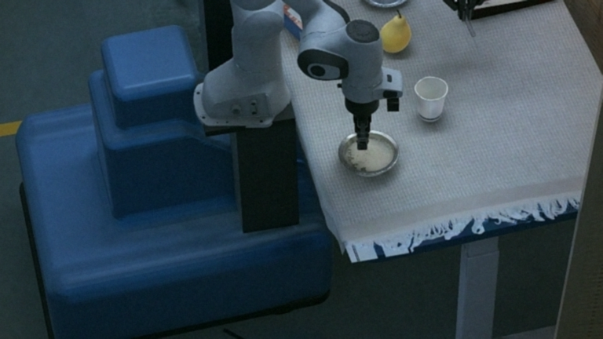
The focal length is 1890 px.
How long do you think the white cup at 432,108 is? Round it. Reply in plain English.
Around 0.1 metres, longest side.
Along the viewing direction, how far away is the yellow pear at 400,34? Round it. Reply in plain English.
Close to 4.4 metres.
